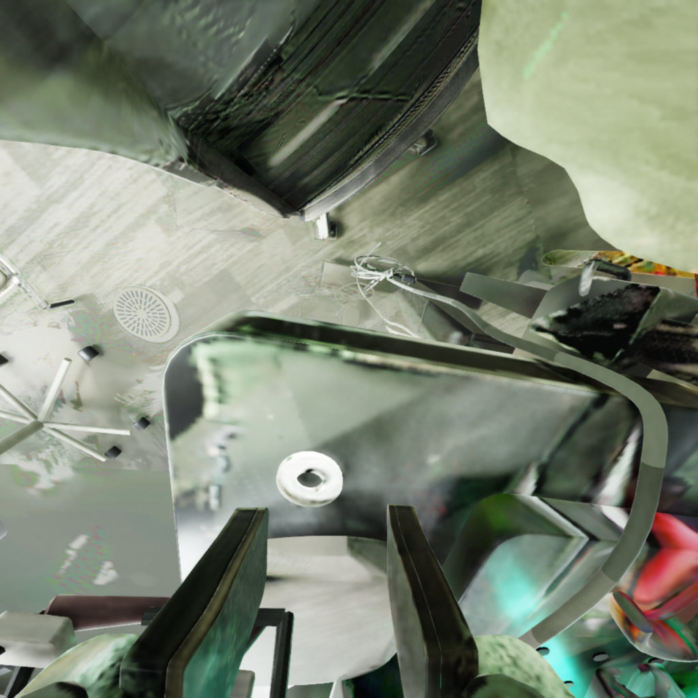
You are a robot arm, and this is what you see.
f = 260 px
the washer at pixel column 329, row 474 range from camera (centimetres) = 7.8
the spot at column 422, row 373 range from camera (centimetres) = 6.9
the spot at column 671, row 156 range from camera (centimetres) = 2.9
the spot at column 176, row 11 range from camera (centimetres) = 7.7
